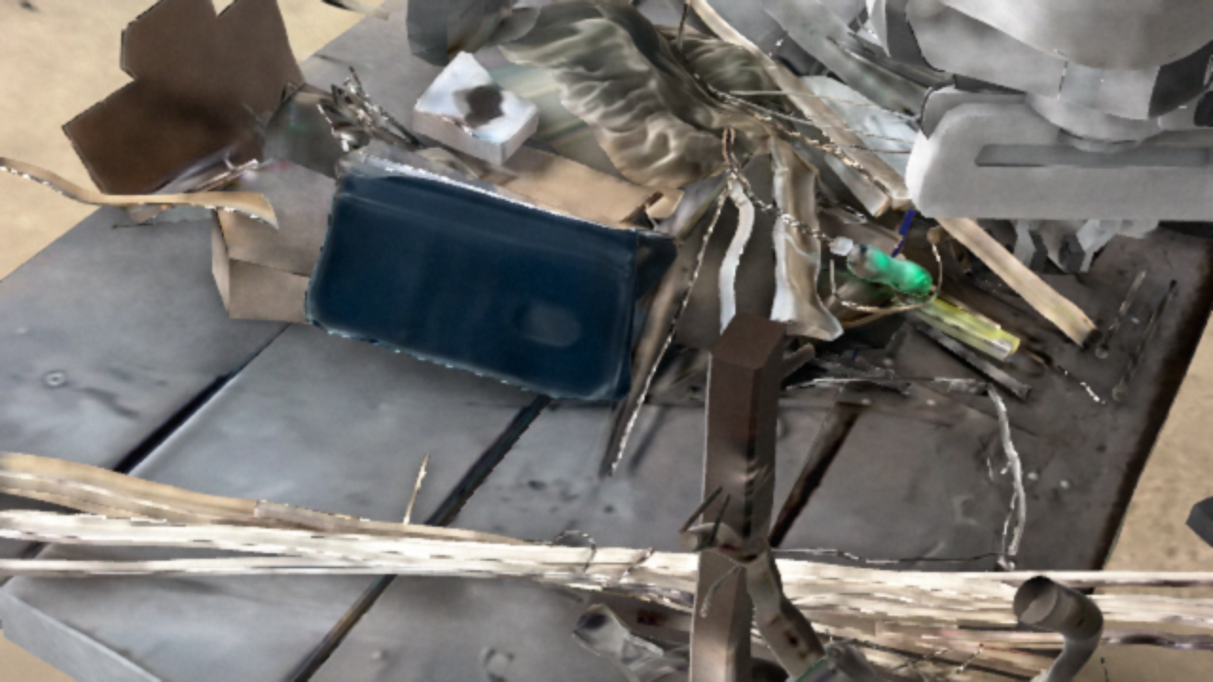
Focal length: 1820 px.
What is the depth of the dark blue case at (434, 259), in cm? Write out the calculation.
Physical size: about 18.2 cm
Edge pixels: (326, 228), (634, 318)
Apparent size = sqrt((634 - 326)^2 + (318 - 228)^2) = 321 px
Depth = focal length * physical size / apparent size = 1820 * 18.2 / 321 = 103.2 cm
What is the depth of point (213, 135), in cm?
109.3
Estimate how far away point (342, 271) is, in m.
1.00
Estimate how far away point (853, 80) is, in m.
1.29
